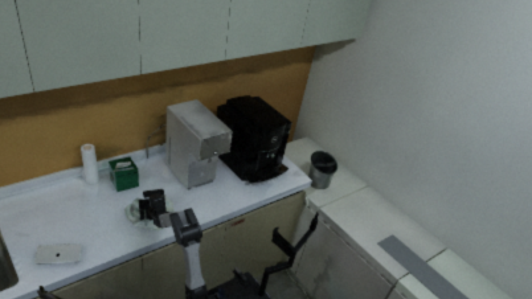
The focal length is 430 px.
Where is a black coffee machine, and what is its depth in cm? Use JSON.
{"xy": [261, 125], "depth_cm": 221.9}
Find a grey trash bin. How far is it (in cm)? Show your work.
Position in the image: (323, 177)
Opposite edges: (320, 188), (325, 152)
Size in the image = √((325 − 320)² + (188 − 152)²) = 36 px
Physical size ≈ 23.1 cm
Distance = focal length × physical size / size in the image = 430 × 23.1 / 36 = 275.9 cm
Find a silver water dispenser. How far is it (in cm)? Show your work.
Position in the image: (192, 122)
Opposite edges: (197, 186), (200, 101)
Size in the image = √((200 − 197)² + (186 − 101)²) = 85 px
Physical size ≈ 43.6 cm
Distance = focal length × physical size / size in the image = 430 × 43.6 / 85 = 220.6 cm
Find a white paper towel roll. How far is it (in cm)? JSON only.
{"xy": [90, 159], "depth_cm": 209.3}
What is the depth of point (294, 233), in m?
2.784
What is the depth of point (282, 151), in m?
2.421
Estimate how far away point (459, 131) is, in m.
2.147
